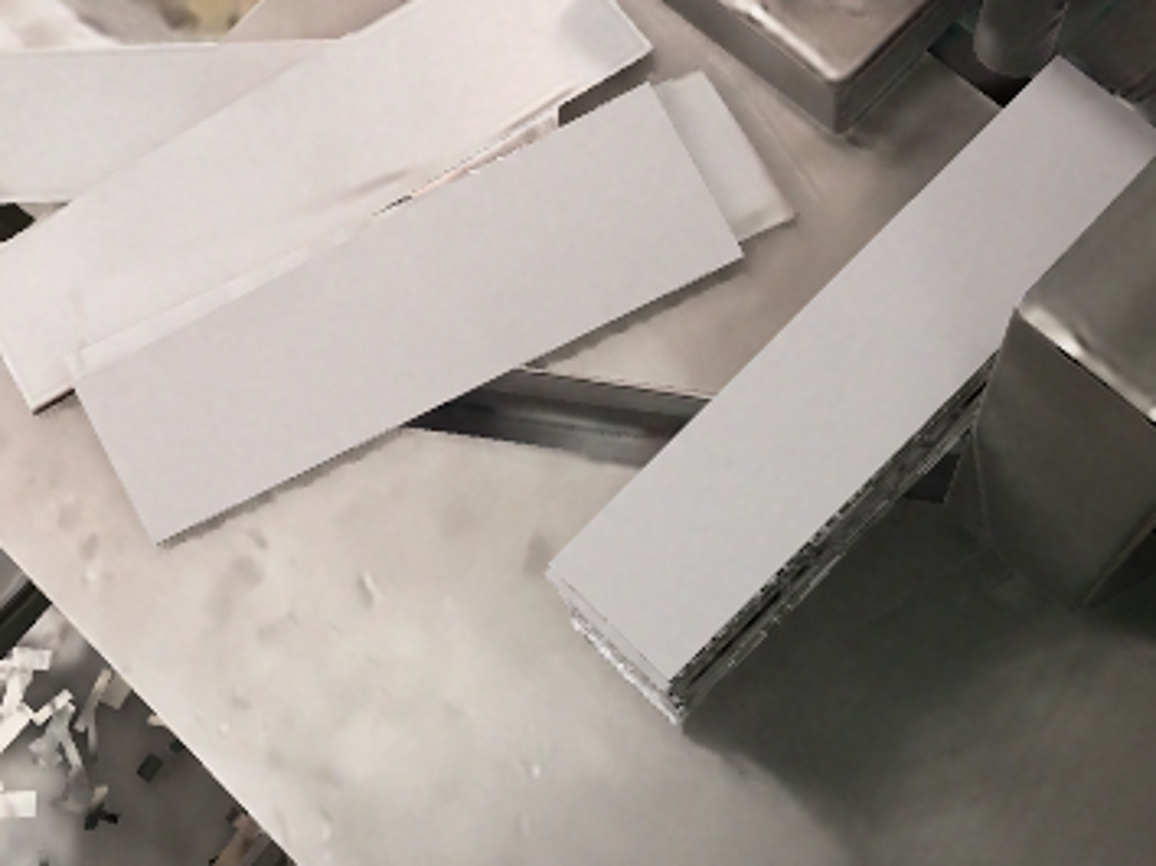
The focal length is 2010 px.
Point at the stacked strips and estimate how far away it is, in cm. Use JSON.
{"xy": [716, 534], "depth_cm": 43.0}
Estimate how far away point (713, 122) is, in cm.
54.7
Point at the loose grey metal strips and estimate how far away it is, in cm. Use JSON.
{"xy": [60, 135], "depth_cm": 58.3}
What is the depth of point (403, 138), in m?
0.561
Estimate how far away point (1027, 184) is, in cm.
44.2
